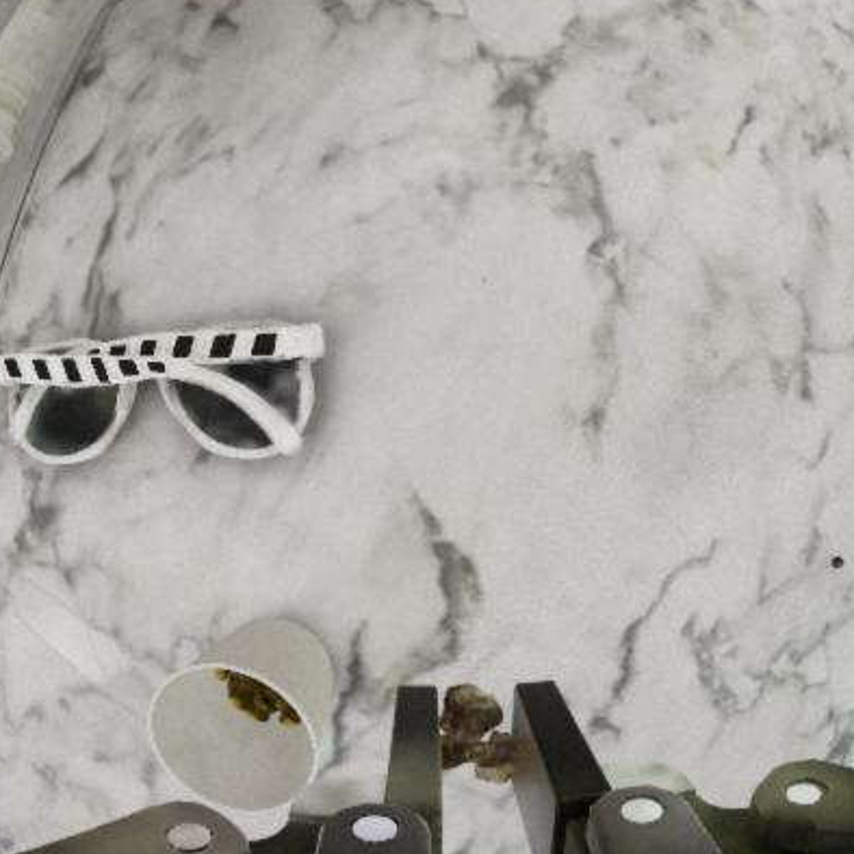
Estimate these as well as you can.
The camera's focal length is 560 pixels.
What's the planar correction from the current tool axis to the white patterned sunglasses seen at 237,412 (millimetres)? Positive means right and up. [-68, 61]
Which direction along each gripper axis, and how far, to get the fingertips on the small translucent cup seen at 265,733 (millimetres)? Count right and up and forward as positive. [-61, -44, 67]
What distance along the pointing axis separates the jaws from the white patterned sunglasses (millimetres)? 75
